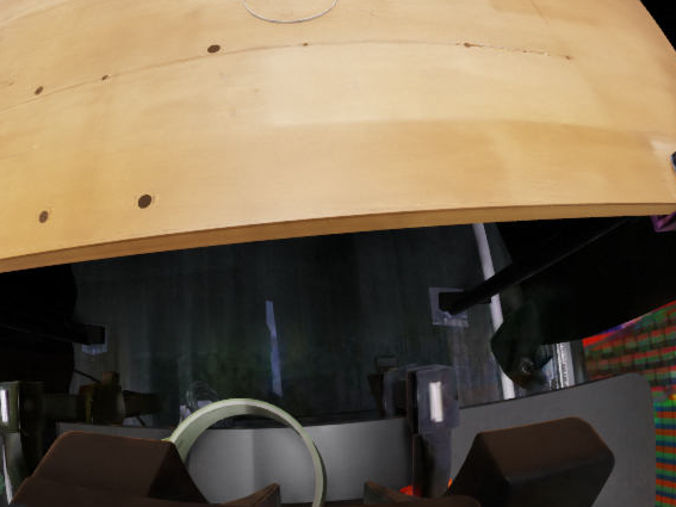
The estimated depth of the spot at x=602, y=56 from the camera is 297 mm.
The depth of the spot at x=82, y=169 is 230 mm.
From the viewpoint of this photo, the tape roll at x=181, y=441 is 180 mm away.
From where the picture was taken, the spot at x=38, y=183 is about 227 mm away.
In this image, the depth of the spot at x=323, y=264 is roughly 1115 mm.
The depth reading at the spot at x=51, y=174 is 229 mm.
